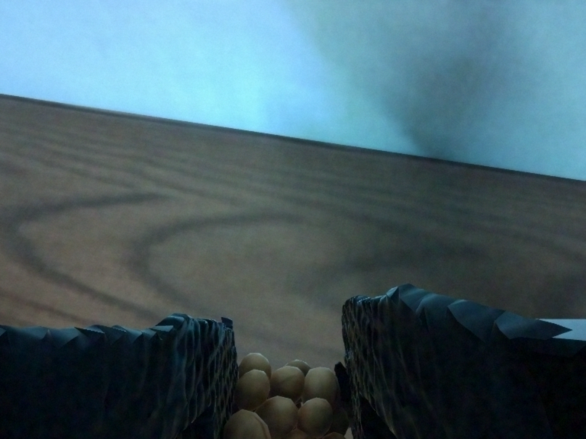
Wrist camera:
Determine the distance from the spot at pixel column 403, row 159 to the spot at pixel column 180, row 206. (in centimeters) Round it. Return JSON.

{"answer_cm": 15}

From this vantage point, how far off is the spot at pixel column 326, row 289 (centimeters)? Round it. Return JSON.

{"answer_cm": 21}

What's the camera depth reading for the spot at pixel column 287, row 347 (centimeters)? Round it. Return JSON.

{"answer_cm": 19}

Who is nearer to the camera, the spot at pixel column 10, row 70 or the spot at pixel column 393, row 75? Return JSON.

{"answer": "spot at pixel column 393, row 75"}

Which is closer to the camera if you compare the spot at pixel column 403, row 159 and the spot at pixel column 140, row 265? Return JSON.

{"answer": "spot at pixel column 140, row 265"}

How far do you reckon the spot at pixel column 287, row 347 is from the spot at pixel column 140, row 265 (centimeters)? Round it. Return JSON.

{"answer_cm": 10}

How far does the camera sit from the spot at pixel column 180, row 206 (centimeters)? Round it. Return JSON.

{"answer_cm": 23}

